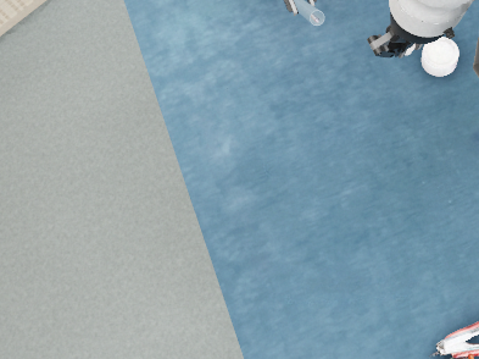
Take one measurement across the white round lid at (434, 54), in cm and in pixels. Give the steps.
Real size ~ 5.7 cm
Edge pixels: (423, 52), (457, 60)
Size in the image = sqrt((457 - 423)**2 + (60 - 52)**2) = 35 px
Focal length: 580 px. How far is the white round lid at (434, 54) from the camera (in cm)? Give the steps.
Distance = focal length * real size / size in the image = 580 * 5.7 / 35 = 94.5 cm
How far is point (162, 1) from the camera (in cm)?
108.7
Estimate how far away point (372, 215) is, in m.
0.902
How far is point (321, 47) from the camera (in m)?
1.018
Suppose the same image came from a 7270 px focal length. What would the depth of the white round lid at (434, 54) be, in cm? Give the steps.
Distance = focal length * real size / size in the image = 7270 * 5.7 / 35 = 1184.0 cm
